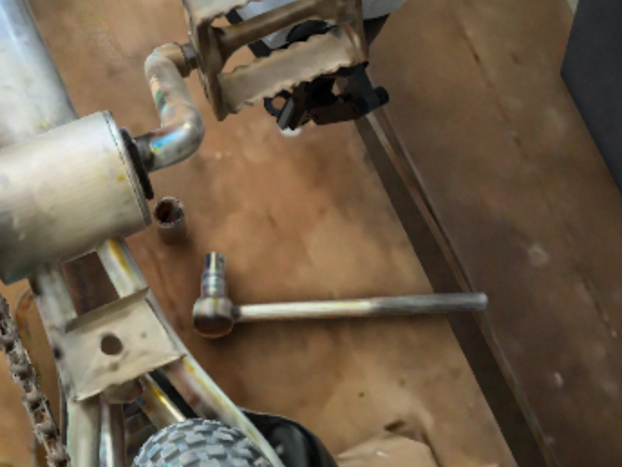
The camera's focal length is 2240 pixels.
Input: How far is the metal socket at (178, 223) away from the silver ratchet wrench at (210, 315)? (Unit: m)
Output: 0.06
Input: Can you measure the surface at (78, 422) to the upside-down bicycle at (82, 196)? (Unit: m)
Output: 0.10
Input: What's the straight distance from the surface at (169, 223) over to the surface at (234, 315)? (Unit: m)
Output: 0.07
